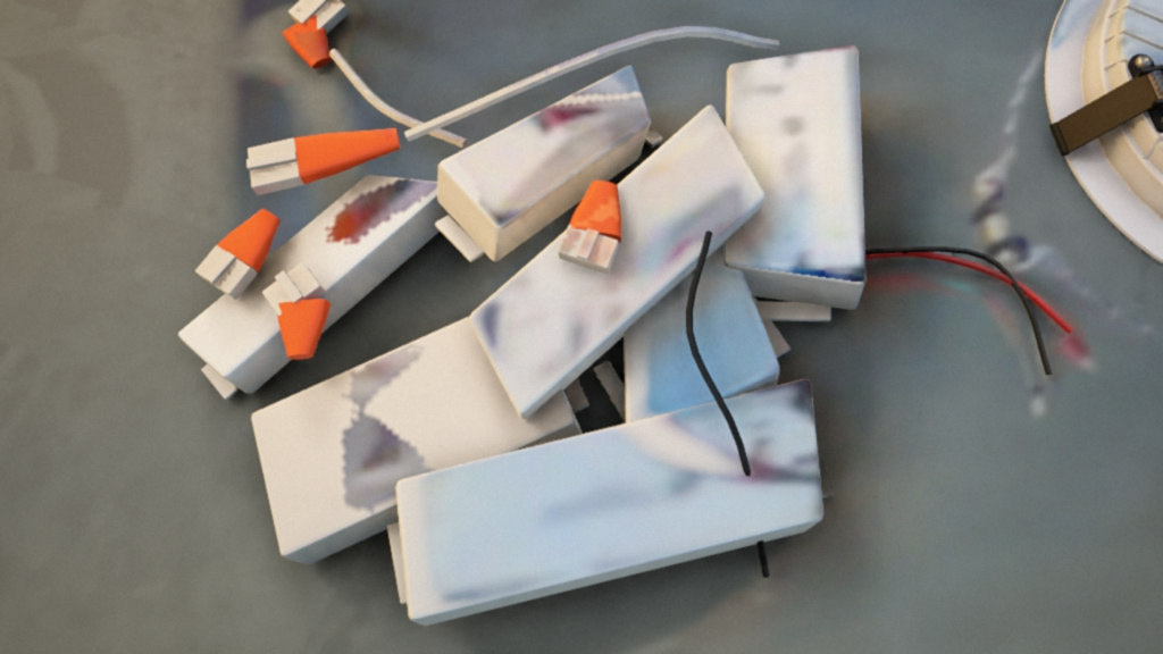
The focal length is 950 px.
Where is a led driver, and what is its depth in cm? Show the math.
Position in the image: (813, 199)
Edges: (787, 55), (796, 321)
Size in pixels = sqrt((796 - 787)**2 + (321 - 55)**2) = 266 px
Actual size ~ 9.5 cm
Depth = focal length * actual size / size in pixels = 950 * 9.5 / 266 = 33.9 cm
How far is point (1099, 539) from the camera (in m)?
0.30
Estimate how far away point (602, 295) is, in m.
0.30
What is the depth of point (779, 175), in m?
0.32
